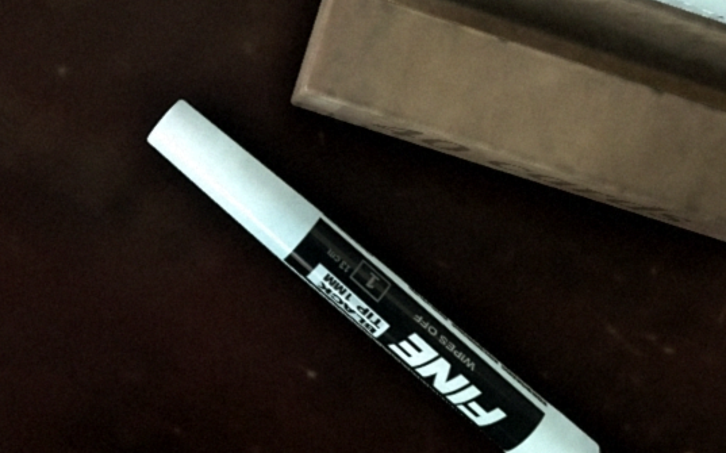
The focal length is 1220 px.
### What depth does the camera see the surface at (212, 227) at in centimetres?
20.1 cm

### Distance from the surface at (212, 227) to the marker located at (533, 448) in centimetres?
6.3 cm

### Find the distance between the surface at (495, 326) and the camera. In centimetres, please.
20.8 cm

